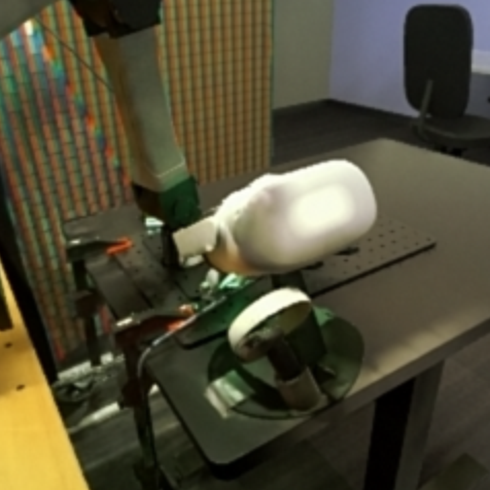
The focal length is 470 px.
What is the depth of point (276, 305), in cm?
41.5
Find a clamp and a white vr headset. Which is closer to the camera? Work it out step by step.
Clamp: pixel (130, 340), depth ≈ 55.3 cm
White vr headset: pixel (283, 231), depth ≈ 41.7 cm
Comparison: 41.7 < 55.3
Closer to the camera: white vr headset
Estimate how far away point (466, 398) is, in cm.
152.8
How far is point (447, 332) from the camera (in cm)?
57.2
